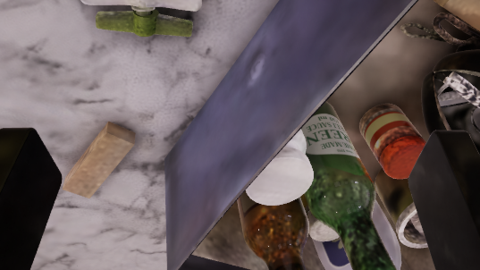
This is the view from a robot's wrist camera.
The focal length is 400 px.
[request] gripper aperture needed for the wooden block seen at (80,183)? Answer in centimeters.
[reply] 2.8 cm
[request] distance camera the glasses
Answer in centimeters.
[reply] 32.6 cm
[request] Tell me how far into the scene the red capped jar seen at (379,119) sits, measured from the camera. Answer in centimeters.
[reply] 35.0 cm
